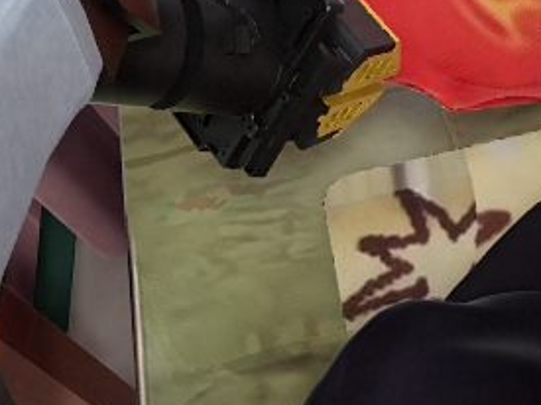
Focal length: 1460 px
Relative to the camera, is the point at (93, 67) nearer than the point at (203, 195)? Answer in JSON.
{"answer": true}
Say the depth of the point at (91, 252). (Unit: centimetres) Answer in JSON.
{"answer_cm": 147}
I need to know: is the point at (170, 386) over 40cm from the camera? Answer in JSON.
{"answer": true}
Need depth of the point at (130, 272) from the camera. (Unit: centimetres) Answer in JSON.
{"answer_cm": 87}
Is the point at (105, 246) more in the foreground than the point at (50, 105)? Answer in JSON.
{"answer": false}
